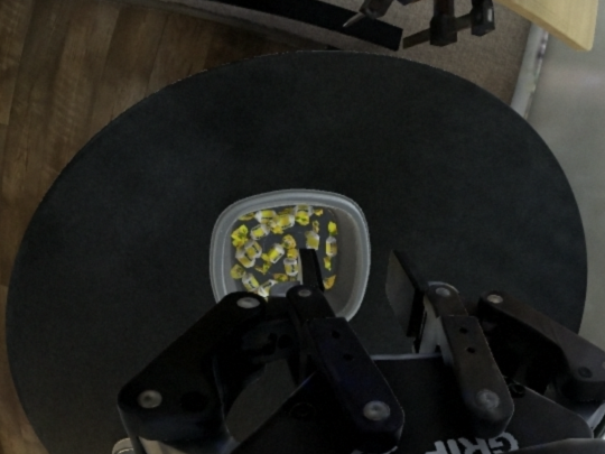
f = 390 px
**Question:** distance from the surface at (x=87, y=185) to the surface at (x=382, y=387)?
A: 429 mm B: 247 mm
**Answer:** A: 429 mm

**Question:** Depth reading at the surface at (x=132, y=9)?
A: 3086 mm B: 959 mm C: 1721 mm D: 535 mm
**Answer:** B: 959 mm

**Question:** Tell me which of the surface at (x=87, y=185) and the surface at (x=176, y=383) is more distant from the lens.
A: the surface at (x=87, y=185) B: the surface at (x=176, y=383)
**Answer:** A: the surface at (x=87, y=185)

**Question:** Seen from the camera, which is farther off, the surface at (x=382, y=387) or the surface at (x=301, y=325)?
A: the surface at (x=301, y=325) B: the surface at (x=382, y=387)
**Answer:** A: the surface at (x=301, y=325)

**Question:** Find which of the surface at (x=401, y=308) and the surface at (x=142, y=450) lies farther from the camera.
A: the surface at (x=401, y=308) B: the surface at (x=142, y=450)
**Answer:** A: the surface at (x=401, y=308)

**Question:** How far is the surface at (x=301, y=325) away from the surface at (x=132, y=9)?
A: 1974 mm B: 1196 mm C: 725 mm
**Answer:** B: 1196 mm

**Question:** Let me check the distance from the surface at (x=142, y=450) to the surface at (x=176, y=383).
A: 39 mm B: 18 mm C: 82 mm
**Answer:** B: 18 mm

